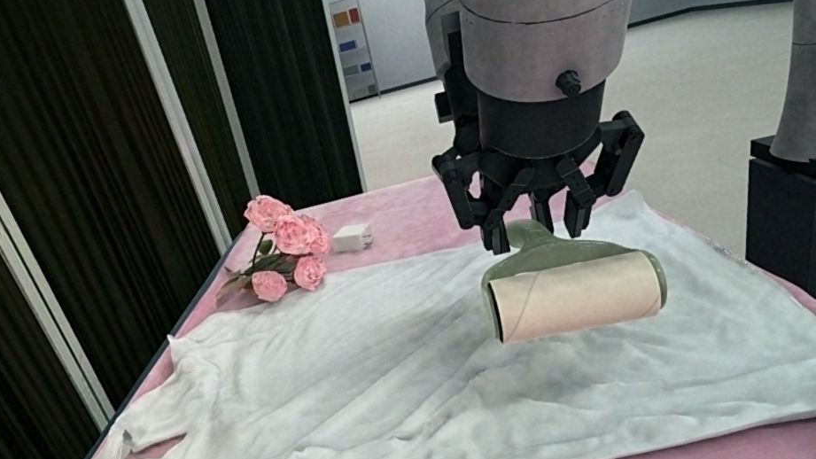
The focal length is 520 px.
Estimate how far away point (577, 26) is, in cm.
24.7
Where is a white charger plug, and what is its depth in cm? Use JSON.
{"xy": [359, 237], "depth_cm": 81.5}
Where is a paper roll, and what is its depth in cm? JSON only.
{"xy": [638, 293], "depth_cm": 32.2}
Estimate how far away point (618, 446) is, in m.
0.347
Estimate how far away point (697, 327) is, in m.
0.441
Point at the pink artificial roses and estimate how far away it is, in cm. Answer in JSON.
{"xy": [311, 236], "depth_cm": 72.1}
